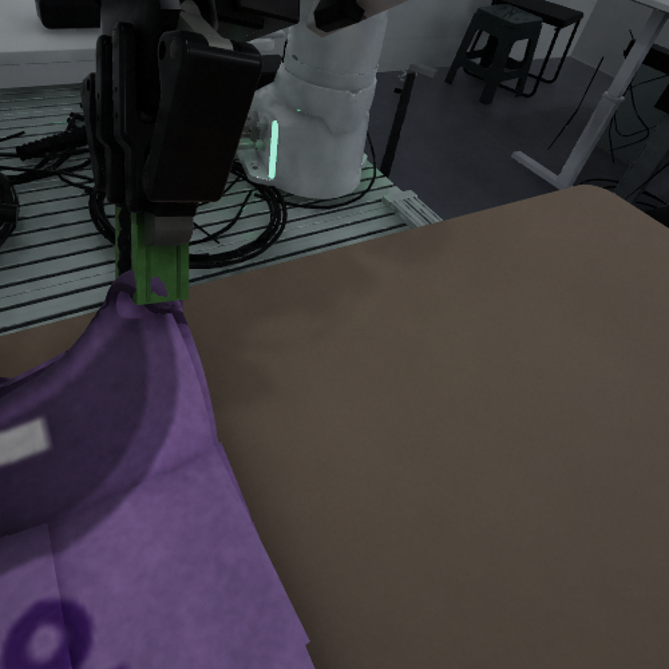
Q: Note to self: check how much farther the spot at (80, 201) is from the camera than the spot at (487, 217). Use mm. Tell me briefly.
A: 89 millimeters behind.
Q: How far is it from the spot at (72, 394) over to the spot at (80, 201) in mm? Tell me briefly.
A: About 453 millimeters.
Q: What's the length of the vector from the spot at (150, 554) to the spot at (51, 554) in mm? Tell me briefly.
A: Straight line: 34 millimeters.
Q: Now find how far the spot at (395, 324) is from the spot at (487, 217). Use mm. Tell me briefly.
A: Roughly 180 millimeters in a straight line.
